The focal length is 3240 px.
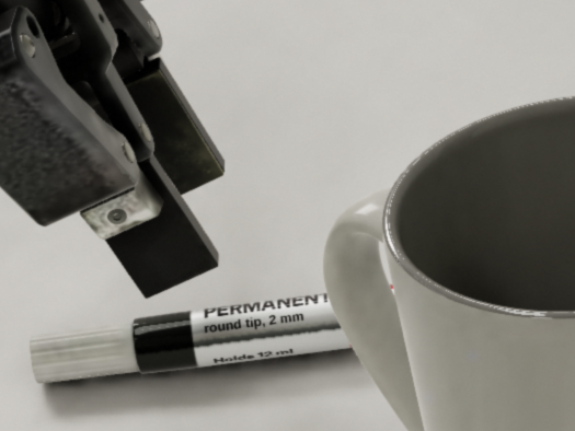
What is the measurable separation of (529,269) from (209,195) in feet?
0.745

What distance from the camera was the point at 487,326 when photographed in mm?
639

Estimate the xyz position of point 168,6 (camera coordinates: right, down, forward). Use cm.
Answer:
(-3.8, -6.6, 102.7)

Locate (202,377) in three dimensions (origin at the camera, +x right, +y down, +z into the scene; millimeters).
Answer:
(-23, 43, 853)

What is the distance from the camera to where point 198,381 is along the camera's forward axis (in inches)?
33.54

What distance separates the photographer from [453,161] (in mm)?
693

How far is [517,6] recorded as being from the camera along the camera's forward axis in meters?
0.996

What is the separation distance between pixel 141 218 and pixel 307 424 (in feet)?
0.254

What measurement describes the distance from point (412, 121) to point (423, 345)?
0.958 ft

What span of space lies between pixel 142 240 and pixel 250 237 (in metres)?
0.103

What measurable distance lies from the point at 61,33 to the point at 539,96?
212mm

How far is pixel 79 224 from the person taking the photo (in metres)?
0.925

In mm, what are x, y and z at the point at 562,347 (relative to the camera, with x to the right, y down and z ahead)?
(54, 26, 635)

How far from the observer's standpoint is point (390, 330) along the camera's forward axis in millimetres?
742

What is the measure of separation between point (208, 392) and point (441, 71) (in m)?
0.165

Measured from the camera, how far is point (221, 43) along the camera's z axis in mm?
1002

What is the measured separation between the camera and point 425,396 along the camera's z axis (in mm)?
673

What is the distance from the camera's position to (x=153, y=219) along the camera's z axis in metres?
0.803
